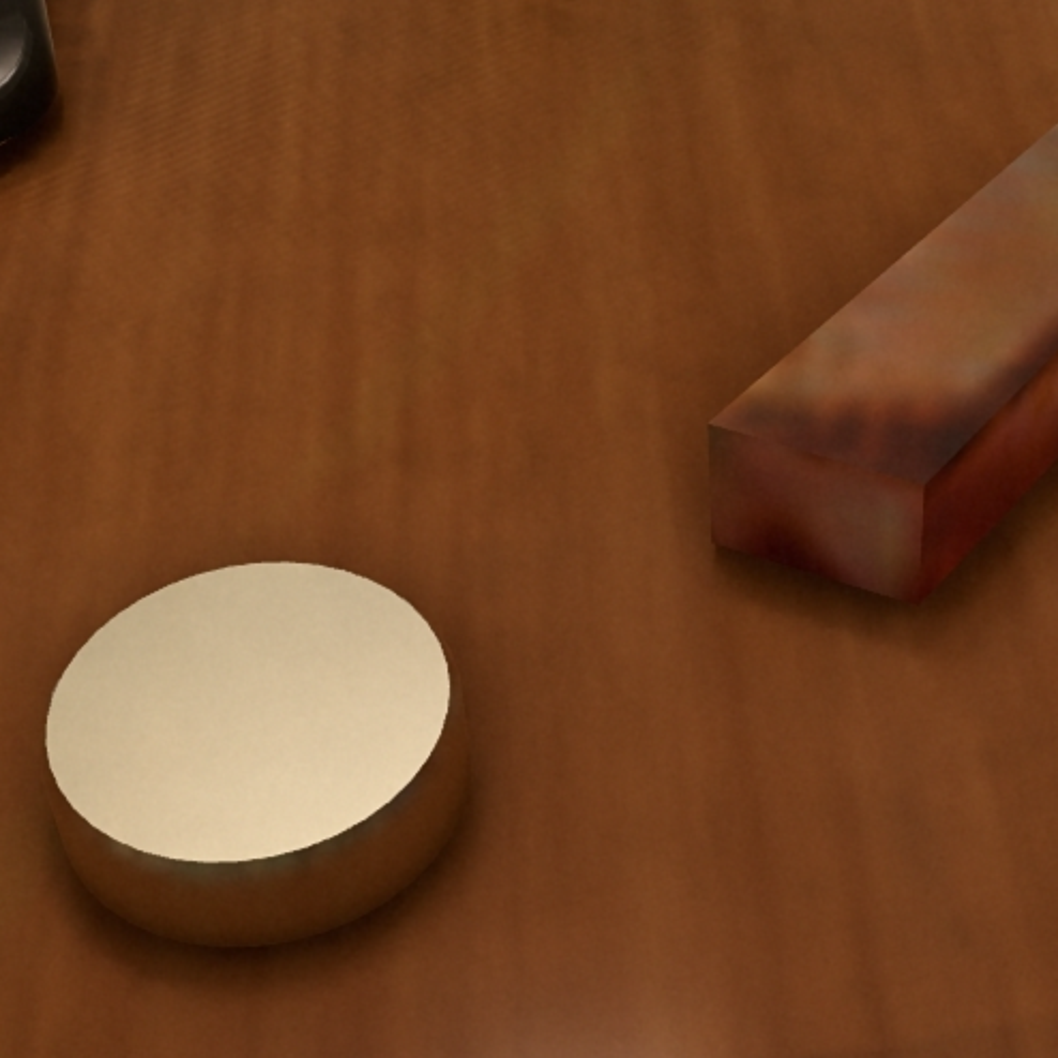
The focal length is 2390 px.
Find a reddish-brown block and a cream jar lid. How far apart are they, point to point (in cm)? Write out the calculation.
Reddish-brown block: pixel (966, 431), depth ~ 22.9 cm
Cream jar lid: pixel (307, 731), depth ~ 21.1 cm
Gap across the image ~ 6.6 cm
Depth gap = 22.9 - 21.1 = 1.8 cm
Total distance = sqrt(gap across the image**2 + depth gap**2) = sqrt(6.6**2 + 1.8**2) = 6.8 cm
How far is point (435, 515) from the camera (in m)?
0.248
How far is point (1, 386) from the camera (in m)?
0.266
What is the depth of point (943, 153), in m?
0.291
